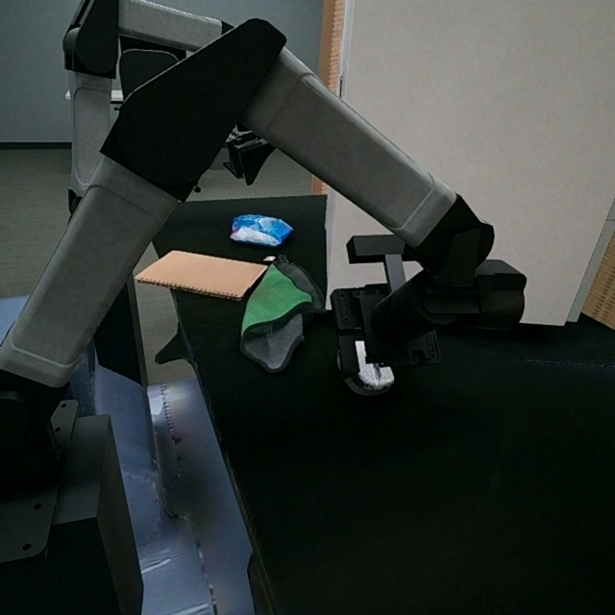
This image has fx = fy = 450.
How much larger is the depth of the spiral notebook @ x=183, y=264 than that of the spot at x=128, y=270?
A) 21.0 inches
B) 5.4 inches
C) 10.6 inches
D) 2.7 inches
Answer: A
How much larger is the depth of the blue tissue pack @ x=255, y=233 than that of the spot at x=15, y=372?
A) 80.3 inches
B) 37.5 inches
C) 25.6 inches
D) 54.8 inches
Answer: C
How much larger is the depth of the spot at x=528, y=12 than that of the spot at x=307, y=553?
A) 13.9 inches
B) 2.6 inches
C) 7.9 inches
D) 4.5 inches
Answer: D
